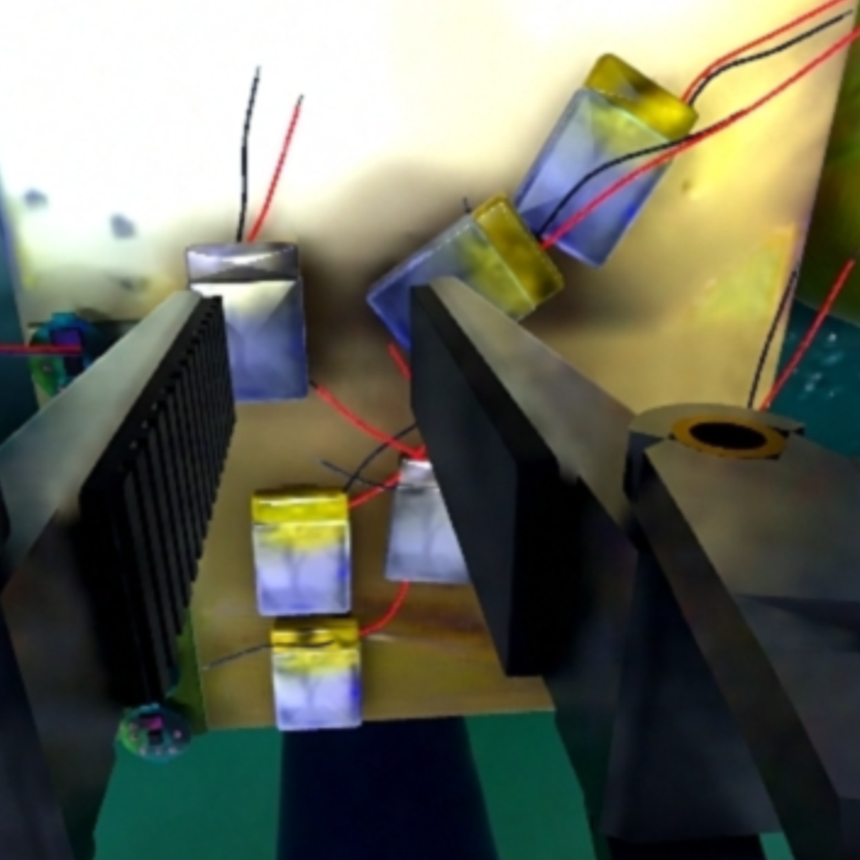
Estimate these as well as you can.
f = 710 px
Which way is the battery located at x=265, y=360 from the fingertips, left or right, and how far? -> Left: 1.0 cm.
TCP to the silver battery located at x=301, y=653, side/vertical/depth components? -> Left: 0.5 cm, down: 7.5 cm, forward: 2.0 cm.
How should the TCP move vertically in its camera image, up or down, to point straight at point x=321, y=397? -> Down.
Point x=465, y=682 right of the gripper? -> Yes.
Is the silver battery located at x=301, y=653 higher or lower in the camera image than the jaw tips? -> Lower.
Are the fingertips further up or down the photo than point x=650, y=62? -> Down.
